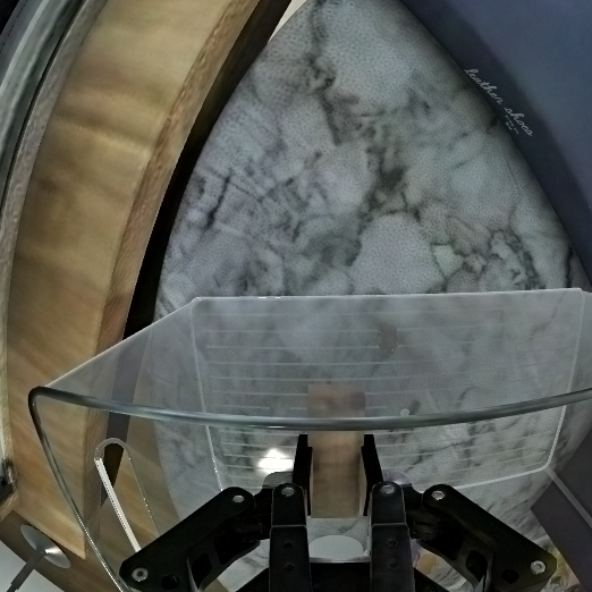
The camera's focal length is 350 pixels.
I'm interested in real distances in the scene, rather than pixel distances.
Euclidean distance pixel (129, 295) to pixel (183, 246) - 4.2 cm.
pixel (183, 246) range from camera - 18.9 cm.
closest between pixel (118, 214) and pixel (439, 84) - Pixel (118, 214).
